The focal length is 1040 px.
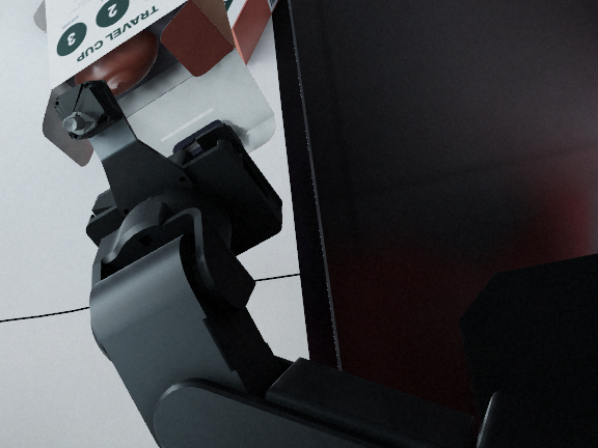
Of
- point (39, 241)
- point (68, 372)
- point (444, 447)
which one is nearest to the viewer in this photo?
point (444, 447)

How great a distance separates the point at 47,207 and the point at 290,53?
288mm

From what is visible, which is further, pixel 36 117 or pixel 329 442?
pixel 36 117

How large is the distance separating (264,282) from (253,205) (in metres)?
0.30

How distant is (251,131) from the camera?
2.339 feet

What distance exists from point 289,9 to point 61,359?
441 mm

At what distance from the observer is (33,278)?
963mm

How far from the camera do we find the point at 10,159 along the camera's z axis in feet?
3.47

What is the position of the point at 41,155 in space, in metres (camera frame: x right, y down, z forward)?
(-0.260, -0.070, 1.052)

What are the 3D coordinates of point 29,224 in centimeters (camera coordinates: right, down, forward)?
(-25.8, 0.0, 100.2)

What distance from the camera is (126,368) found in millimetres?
526

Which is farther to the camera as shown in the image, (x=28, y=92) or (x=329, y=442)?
(x=28, y=92)

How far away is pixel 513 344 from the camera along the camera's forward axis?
1362mm

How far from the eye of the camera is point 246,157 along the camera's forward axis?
24.54 inches

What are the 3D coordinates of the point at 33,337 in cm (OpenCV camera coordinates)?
(-23.5, 10.1, 92.4)

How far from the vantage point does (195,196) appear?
0.60m

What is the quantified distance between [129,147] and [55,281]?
1.316 ft

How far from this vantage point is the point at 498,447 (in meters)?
0.49

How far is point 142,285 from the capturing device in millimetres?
523

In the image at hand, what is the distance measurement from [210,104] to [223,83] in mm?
17

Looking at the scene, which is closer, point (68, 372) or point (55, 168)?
point (68, 372)

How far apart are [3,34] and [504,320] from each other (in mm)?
726

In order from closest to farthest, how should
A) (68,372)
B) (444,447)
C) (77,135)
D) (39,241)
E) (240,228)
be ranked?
(444,447) < (77,135) < (240,228) < (68,372) < (39,241)
